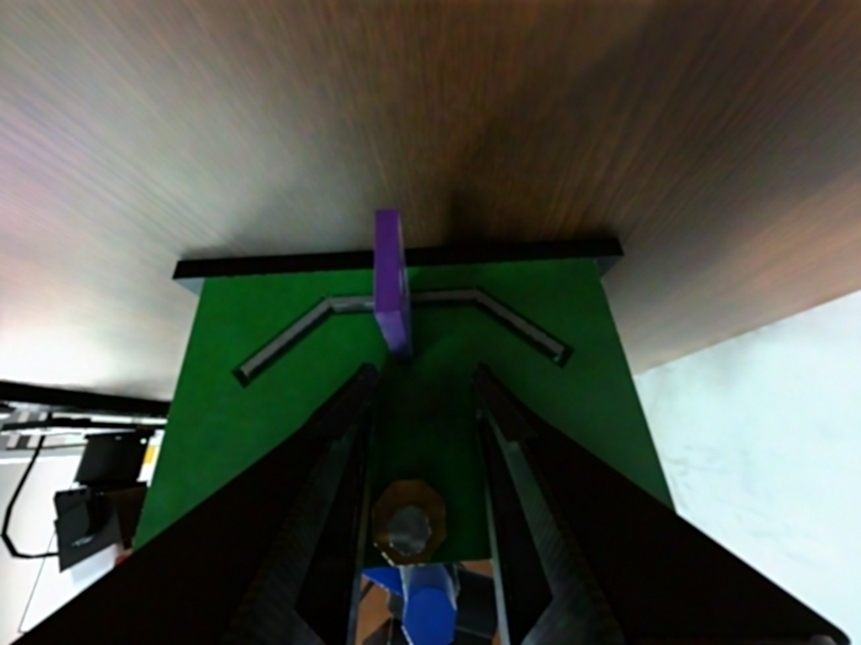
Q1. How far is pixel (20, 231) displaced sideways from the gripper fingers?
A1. Maybe 14.8 centimetres to the left.

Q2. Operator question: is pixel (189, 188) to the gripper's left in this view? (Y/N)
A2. Y

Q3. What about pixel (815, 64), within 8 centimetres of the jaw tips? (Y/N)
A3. N

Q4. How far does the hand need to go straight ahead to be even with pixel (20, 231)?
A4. Something like 3.6 centimetres.

